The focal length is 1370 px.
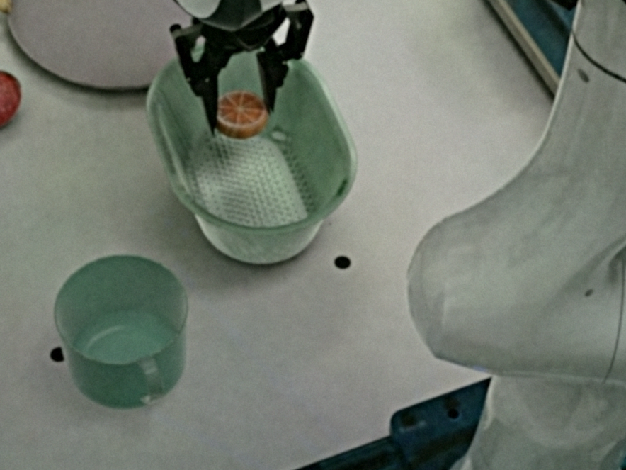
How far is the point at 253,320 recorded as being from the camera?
1328mm

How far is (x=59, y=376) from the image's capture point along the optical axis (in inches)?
50.38

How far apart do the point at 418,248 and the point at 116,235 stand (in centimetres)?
56.6

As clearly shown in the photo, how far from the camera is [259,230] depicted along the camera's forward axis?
1.272m

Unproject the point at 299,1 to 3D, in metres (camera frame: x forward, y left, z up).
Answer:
(1.296, 0.013, 0.222)

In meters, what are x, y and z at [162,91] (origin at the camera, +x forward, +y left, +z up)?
(1.380, 0.152, 0.145)

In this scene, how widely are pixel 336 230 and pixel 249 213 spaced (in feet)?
0.300

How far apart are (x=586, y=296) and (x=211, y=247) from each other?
0.615 meters

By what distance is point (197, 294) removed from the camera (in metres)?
1.344

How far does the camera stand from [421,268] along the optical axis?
867 mm

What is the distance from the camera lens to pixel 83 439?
1.240 meters

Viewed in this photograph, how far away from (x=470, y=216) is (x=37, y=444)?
0.549 m

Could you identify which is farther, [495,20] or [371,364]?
[495,20]

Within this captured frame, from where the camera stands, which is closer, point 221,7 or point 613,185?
point 613,185

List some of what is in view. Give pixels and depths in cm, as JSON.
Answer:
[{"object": "green cup", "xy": [105, 305], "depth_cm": 129.5}, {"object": "orange slice", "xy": [239, 118], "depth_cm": 136.7}]

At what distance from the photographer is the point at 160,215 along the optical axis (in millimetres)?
1401

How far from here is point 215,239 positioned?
1.346 metres

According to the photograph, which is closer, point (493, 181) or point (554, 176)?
point (554, 176)
